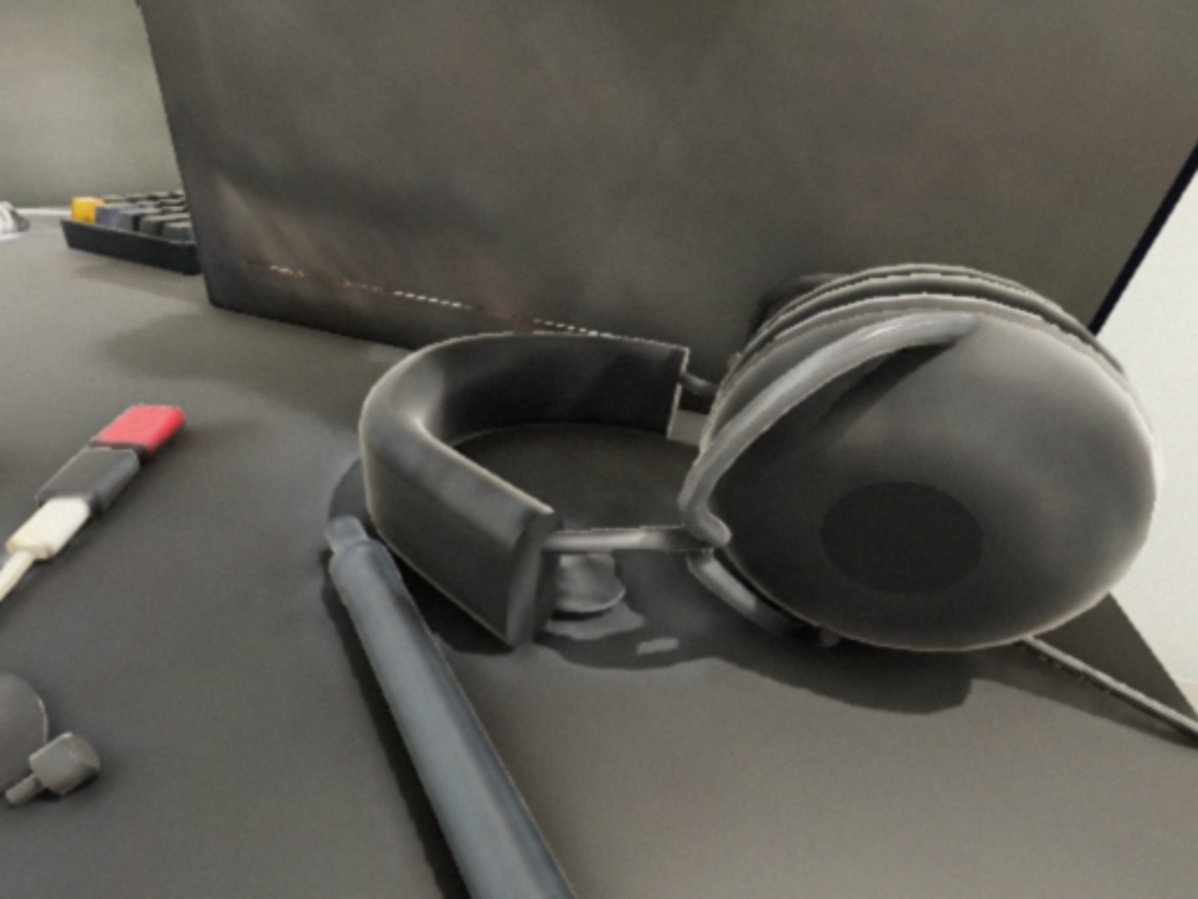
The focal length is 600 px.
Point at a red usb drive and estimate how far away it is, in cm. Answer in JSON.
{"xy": [117, 459], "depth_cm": 19.1}
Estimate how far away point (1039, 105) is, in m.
0.206
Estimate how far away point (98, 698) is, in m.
0.130
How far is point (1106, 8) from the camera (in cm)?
19.0
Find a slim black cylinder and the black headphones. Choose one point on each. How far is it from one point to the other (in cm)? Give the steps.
Slim black cylinder: at (418, 689), depth ≈ 12.3 cm
Black headphones: at (999, 459), depth ≈ 11.8 cm
Difference in the image plane ≈ 12.5 cm
Depth difference = 12.3 - 11.8 = 0.5 cm
Total distance = sqrt(difference in the image plane^2 + depth difference^2) = sqrt(12.5^2 + 0.5^2) = 12.5 cm
